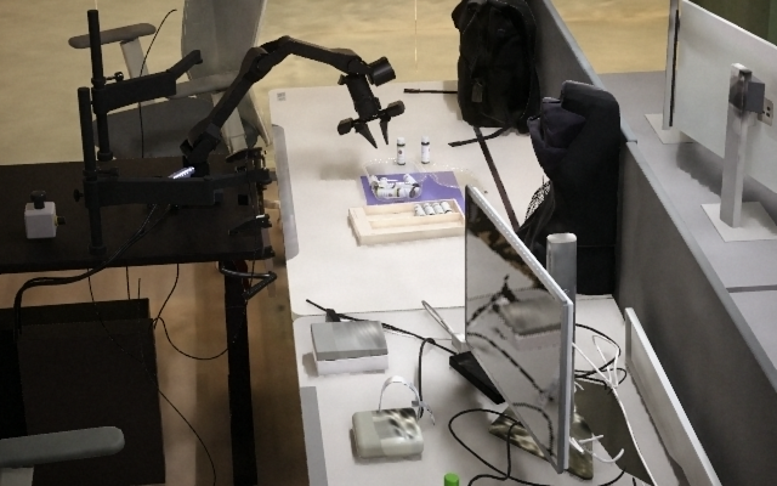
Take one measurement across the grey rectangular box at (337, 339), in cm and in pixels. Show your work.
True span ≈ 16.2 cm
Endpoints: (313, 342), (384, 335)
Span in the image = √((384 - 313)² + (342 - 335)²) = 71 px
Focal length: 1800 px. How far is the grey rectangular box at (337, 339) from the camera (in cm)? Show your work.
Distance = focal length · true span / span in the image = 1800 · 16.2 / 71 = 410.7 cm
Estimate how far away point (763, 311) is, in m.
4.177
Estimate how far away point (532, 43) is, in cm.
518.7
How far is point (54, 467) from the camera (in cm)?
482.8
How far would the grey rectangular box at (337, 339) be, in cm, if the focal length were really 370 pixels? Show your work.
Distance = focal length · true span / span in the image = 370 · 16.2 / 71 = 84.4 cm
